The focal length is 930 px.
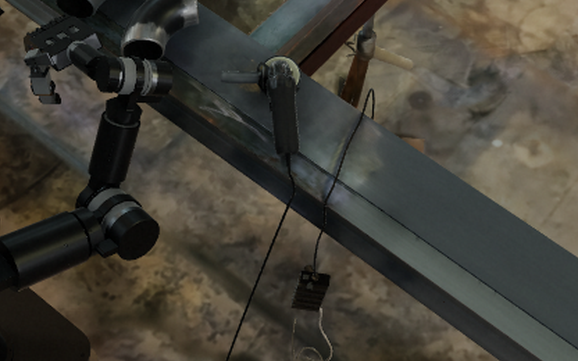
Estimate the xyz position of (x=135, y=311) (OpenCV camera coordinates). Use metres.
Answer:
(-0.556, 0.476, 3.407)

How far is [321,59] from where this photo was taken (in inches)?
108.63

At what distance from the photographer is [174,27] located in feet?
7.995

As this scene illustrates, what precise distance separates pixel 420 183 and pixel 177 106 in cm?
72.6

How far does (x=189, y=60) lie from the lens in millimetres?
2462

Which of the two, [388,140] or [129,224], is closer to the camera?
[129,224]

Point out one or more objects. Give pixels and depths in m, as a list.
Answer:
- dark ribbed block [302,297]: 2.688 m
- angle grinder [274,72]: 2.343 m

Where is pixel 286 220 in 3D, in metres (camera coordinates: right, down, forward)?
(-0.007, 0.152, 3.589)

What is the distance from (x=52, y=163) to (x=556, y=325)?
226.4 cm

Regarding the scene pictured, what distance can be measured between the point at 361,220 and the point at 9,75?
220.8cm

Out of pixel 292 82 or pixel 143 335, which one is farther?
pixel 143 335

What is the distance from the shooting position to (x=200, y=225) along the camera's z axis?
3.576 meters

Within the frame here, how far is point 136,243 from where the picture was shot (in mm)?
1833

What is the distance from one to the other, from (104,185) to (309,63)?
0.984 m

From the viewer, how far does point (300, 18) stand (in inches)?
100.23

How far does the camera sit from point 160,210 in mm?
3607

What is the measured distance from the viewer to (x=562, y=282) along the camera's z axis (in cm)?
215.8

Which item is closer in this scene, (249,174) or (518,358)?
(518,358)
